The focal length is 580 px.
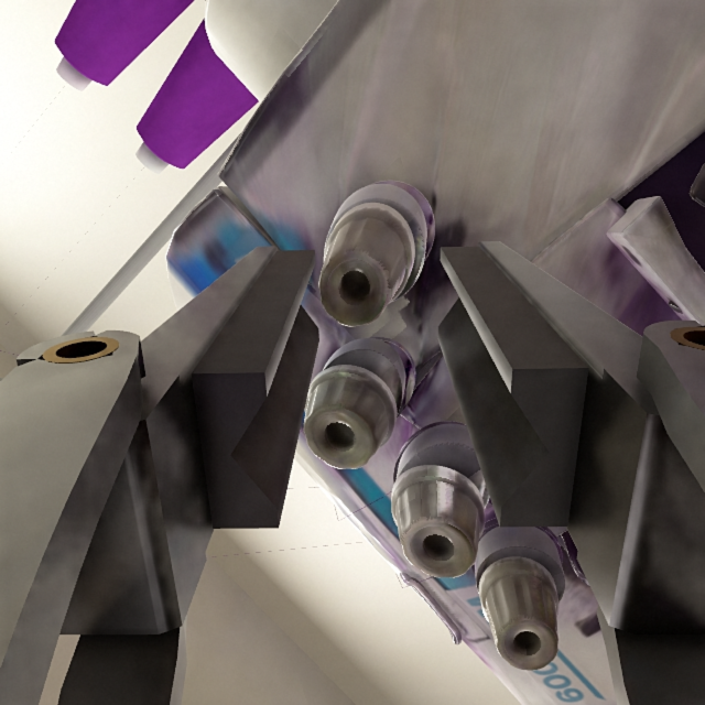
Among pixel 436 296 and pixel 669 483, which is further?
pixel 436 296

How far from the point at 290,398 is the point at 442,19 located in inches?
4.14

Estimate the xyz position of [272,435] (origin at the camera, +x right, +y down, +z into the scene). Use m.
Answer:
(-0.010, 0.011, 0.074)

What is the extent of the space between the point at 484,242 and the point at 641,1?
72mm

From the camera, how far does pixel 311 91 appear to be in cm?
14.9

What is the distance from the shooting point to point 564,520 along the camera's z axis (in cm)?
6.4

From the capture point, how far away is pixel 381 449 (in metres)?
0.182

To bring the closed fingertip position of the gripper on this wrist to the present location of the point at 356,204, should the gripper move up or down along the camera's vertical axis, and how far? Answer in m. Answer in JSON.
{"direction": "up", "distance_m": 0.024}

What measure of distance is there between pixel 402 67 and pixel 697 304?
0.292 feet

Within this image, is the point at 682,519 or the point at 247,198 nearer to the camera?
the point at 682,519

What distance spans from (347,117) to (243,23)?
7.4 centimetres

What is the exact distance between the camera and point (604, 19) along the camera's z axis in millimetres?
133

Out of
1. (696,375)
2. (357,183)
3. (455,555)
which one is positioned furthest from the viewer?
(357,183)

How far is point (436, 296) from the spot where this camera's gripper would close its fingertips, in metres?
0.042

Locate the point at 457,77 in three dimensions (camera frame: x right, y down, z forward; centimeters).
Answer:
(2.5, -6.7, 14.1)

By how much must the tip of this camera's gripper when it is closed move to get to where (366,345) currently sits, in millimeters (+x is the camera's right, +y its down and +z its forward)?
(-2, 10, 33)

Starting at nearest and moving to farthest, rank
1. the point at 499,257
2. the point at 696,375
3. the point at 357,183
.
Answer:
1. the point at 696,375
2. the point at 499,257
3. the point at 357,183

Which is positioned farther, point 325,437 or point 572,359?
point 325,437

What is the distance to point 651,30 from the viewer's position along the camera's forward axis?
131 millimetres

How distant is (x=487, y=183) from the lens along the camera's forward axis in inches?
5.75

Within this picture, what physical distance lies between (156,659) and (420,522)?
0.086 meters

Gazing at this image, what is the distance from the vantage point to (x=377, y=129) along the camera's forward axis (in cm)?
14.8

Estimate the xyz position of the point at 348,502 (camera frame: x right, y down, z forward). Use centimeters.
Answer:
(-0.1, 5.1, 19.7)

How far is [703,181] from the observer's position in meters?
0.127

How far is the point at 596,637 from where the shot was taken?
0.186 meters

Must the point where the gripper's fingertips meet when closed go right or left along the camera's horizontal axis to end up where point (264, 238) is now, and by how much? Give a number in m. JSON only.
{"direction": "left", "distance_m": 0.030}
